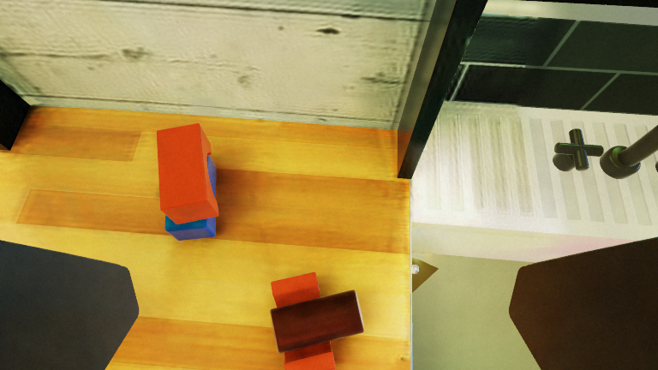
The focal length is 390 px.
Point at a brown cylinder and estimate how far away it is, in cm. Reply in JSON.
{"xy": [331, 313], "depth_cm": 23.7}
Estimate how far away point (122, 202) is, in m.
0.308
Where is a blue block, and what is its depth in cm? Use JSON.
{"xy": [180, 234], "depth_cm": 27.9}
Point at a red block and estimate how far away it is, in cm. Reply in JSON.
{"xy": [181, 146], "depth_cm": 26.0}
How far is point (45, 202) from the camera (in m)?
0.308
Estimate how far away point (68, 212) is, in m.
0.304
